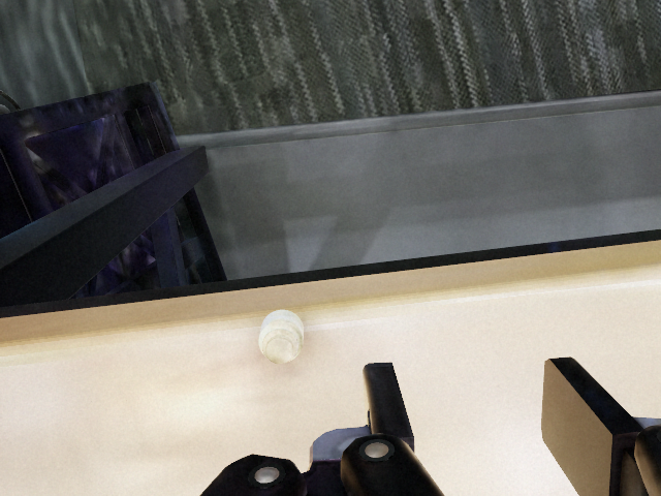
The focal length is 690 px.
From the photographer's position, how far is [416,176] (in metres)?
1.207

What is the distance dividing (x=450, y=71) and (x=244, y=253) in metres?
0.478

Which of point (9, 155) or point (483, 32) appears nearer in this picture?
point (9, 155)

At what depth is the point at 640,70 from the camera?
1.167 m

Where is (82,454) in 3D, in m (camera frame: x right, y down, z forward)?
(-0.085, 0.071, 0.237)

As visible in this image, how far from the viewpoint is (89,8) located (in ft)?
3.736

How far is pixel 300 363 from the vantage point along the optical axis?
0.231 meters

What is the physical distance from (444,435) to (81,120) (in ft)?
2.635

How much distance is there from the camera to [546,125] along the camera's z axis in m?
1.187

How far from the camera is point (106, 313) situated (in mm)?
252

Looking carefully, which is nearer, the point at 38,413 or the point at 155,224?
the point at 38,413

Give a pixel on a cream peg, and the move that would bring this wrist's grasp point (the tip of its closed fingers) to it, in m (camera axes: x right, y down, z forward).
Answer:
[287, 329], offset (-0.046, -0.010, 0.050)

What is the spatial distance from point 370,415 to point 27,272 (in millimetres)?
360

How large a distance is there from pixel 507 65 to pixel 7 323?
1.056 m

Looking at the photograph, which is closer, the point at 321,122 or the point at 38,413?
the point at 38,413

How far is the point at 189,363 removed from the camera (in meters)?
0.230

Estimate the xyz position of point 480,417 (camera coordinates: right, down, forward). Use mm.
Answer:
(52, 58, 237)

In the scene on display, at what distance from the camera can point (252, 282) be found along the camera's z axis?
335 mm
